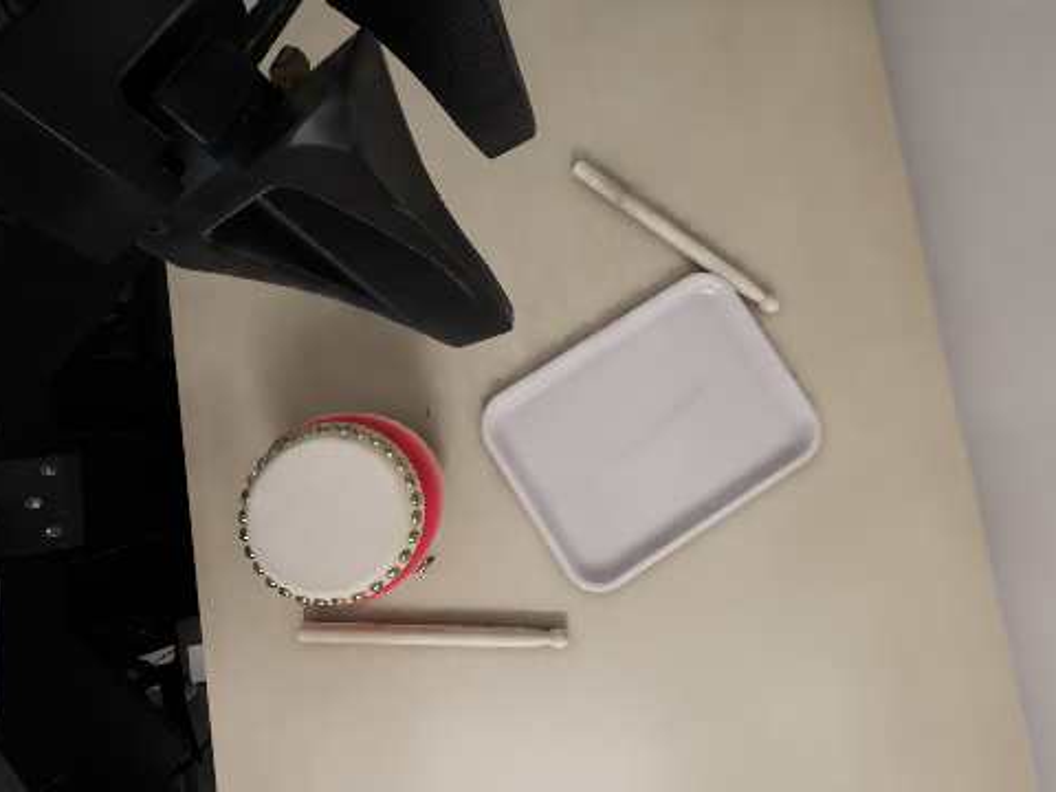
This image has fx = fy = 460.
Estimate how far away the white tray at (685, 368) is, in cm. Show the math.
Real size ≈ 26.4 cm
Edge pixels: (527, 510), (774, 347)
Size in pixels = √((774 − 527)² + (510 − 347)²) = 296 px
Distance = focal length × real size ÷ size in pixels = 460 × 26.4 ÷ 296 = 41.0 cm
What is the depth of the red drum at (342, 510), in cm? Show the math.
Real size ≈ 13.3 cm
Edge pixels: (240, 510), (443, 510)
Size in pixels = 443 − 240 = 203 px
Distance = focal length × real size ÷ size in pixels = 460 × 13.3 ÷ 203 = 30.1 cm
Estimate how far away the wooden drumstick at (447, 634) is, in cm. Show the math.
Real size ≈ 22.6 cm
Edge pixels: (299, 631), (569, 638)
Size in pixels = √((569 − 299)² + (638 − 631)²) = 270 px
Distance = focal length × real size ÷ size in pixels = 460 × 22.6 ÷ 270 = 38.5 cm
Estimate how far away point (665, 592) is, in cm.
41.2
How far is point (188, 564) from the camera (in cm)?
56.2
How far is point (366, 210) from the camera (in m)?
0.078
